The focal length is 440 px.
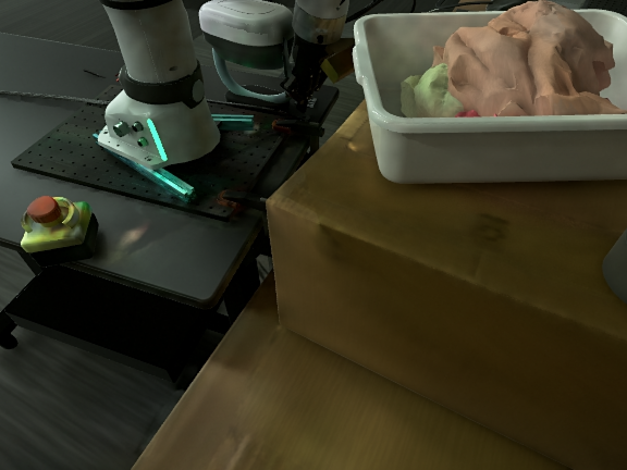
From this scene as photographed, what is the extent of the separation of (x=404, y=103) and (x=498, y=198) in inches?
7.03

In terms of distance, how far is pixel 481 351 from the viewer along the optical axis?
1.538ft

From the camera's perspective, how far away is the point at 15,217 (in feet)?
2.40

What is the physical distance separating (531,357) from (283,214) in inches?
11.47

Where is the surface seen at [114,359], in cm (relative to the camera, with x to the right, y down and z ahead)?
(-57.1, 35.8, 126.2)

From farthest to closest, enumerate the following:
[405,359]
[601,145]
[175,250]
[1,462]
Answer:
[1,462] → [175,250] → [405,359] → [601,145]

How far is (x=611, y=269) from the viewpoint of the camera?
1.327 feet

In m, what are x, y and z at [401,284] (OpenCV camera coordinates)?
(0.092, 0.052, 0.464)

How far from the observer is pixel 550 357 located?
426 millimetres

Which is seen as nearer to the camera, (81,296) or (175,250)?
(175,250)

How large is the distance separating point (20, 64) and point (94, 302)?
672 mm

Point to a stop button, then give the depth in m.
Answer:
[57, 222], 0.630 m

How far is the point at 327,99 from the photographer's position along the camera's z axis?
0.98 metres

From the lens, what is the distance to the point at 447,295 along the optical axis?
44.0 centimetres

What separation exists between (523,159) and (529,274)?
128 millimetres

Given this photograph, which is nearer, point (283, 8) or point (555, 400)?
point (555, 400)

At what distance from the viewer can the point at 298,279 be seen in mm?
561

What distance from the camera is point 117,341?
48.26 inches
